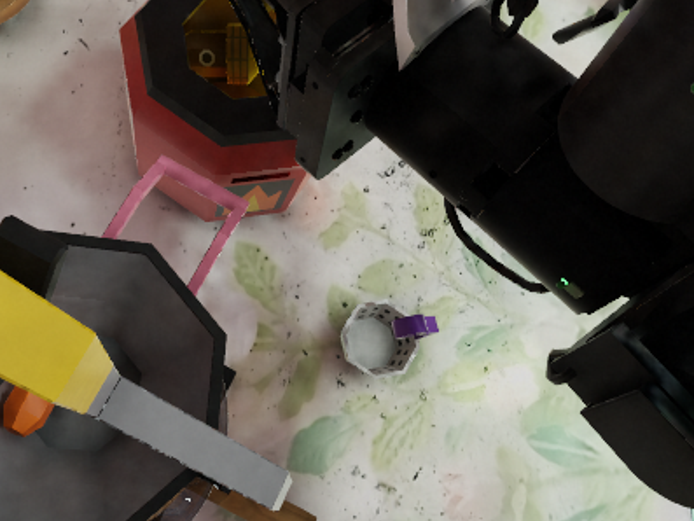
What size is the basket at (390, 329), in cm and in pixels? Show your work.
Physical span ≈ 4.8 cm
Edge pixels: (350, 314), (415, 355)
Apparent span = √((415 − 350)² + (355 − 314)²) = 77 px
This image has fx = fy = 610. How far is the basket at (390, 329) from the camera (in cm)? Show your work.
Depth = focal length × physical span ÷ apparent span = 610 × 4.8 ÷ 77 = 38.0 cm
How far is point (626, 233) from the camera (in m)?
0.187
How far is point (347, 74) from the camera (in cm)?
19.4
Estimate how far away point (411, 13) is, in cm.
18.8
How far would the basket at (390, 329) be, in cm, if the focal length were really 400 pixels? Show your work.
Depth = focal length × physical span ÷ apparent span = 400 × 4.8 ÷ 77 = 24.9 cm
